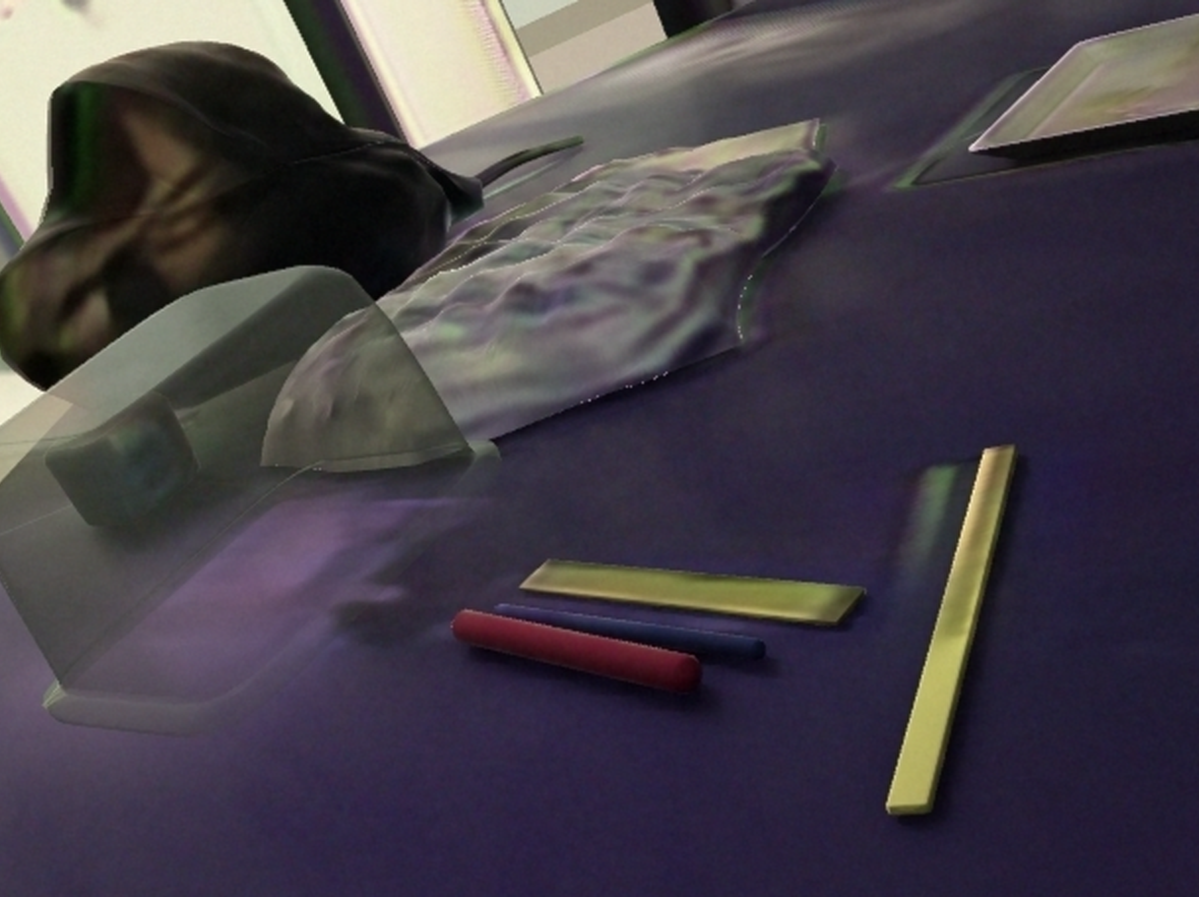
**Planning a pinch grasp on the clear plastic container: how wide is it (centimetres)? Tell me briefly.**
The clear plastic container is approximately 22.2 centimeters in width.

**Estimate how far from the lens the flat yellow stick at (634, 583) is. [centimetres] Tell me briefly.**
From the lens, the flat yellow stick at (634, 583) is about 57.5 centimeters away.

